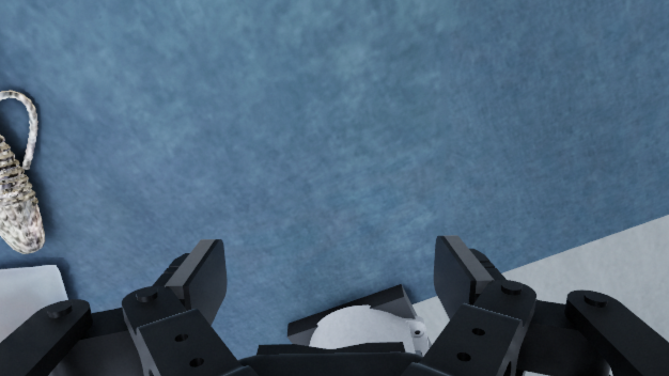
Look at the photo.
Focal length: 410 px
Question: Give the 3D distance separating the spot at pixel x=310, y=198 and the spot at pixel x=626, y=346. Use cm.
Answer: 40.6 cm

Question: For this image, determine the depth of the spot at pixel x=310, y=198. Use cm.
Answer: 47.9 cm

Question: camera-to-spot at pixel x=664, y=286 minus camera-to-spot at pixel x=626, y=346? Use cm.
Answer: 151.1 cm

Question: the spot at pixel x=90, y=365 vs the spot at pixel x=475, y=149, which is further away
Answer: the spot at pixel x=475, y=149

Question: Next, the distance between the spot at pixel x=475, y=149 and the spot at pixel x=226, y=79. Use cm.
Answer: 27.1 cm

